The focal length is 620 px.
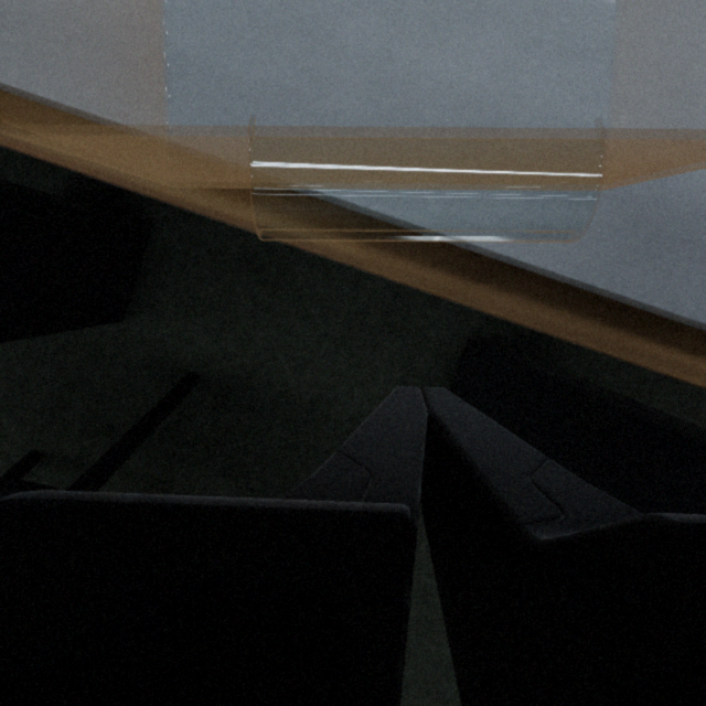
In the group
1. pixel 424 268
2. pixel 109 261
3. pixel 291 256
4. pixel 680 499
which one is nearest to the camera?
pixel 424 268

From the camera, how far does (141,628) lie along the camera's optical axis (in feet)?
0.131

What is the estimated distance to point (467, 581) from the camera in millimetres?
77

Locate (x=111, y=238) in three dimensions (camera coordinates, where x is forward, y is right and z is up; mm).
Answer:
(755, -293, 139)

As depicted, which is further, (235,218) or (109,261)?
(109,261)

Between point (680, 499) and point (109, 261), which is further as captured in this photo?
point (109, 261)

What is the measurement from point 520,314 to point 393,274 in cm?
5.0

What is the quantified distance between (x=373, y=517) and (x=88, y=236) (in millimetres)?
730

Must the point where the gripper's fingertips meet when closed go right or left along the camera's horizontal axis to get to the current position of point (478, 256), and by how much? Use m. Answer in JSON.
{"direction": "right", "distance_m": 0.035}

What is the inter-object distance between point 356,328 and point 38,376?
471mm

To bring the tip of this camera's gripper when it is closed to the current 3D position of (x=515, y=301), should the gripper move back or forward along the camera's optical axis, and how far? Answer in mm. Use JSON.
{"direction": "forward", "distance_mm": 119}

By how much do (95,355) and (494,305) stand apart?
31.43 inches

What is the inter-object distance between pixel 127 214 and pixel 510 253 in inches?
30.97

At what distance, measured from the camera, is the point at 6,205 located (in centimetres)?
51.5

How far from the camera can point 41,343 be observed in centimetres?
90.2

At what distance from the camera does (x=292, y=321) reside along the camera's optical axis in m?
0.901

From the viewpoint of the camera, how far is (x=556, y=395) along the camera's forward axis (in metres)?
0.510

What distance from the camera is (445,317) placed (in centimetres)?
90.2

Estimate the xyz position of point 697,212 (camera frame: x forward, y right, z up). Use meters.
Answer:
(0.208, 0.115, 0.047)

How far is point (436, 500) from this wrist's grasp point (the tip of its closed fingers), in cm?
2.3

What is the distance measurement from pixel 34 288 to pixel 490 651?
0.639 metres

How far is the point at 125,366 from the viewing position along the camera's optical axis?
2.976ft

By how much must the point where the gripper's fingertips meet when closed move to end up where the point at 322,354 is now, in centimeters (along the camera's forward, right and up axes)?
(79.5, -5.6, 0.9)

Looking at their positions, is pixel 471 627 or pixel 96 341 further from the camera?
pixel 96 341

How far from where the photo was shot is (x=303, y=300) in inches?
35.35

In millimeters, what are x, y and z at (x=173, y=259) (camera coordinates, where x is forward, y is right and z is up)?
(890, -257, 133)

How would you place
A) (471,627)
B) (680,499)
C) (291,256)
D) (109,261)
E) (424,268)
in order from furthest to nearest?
1. (291,256)
2. (109,261)
3. (680,499)
4. (424,268)
5. (471,627)
